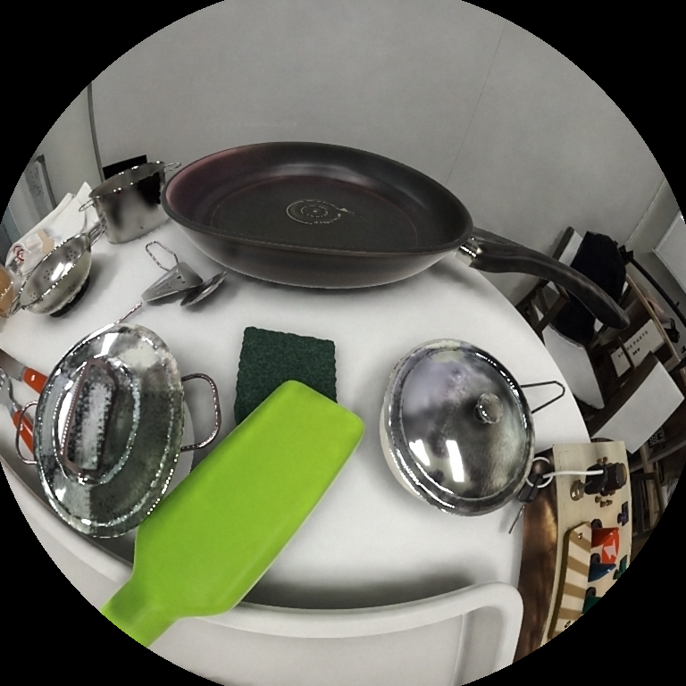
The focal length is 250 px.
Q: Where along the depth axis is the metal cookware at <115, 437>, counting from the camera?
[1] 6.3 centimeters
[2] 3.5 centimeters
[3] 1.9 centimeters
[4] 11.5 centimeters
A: 1
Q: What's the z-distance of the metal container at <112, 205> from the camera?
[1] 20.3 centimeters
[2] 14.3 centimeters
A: 2
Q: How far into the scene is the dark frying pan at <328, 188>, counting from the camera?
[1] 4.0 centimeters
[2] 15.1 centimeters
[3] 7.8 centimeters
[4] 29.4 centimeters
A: 4
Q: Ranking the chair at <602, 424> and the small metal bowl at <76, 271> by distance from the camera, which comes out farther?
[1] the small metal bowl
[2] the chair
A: 2
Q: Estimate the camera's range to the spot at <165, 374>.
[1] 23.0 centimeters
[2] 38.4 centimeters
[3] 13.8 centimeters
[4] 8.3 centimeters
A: 4
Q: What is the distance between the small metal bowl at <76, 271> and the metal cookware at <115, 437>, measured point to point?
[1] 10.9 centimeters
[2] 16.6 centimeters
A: 2
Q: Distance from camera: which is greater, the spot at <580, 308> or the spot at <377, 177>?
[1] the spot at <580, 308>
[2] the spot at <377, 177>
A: 1
